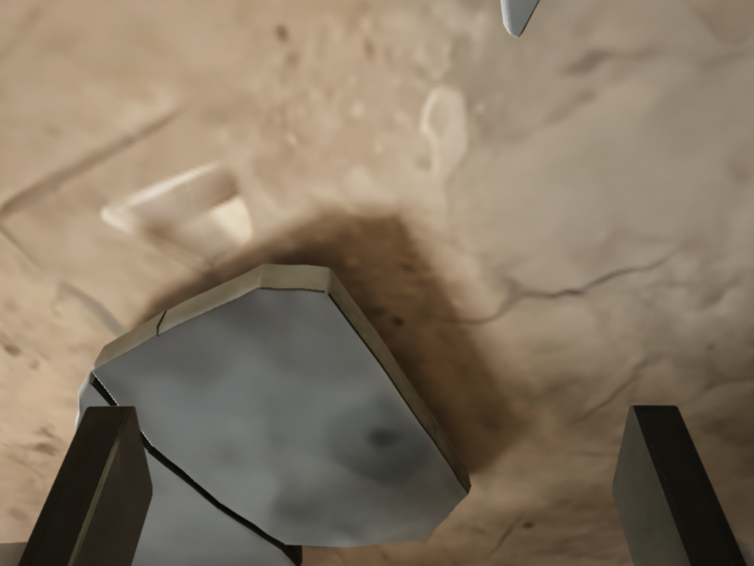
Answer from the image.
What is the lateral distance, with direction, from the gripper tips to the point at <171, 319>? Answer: 96 millimetres left.
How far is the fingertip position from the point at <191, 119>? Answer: 228 millimetres.
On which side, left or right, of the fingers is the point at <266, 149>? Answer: Left.
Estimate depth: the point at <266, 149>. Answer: 358 millimetres.
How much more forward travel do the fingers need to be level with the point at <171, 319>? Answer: 186 millimetres.
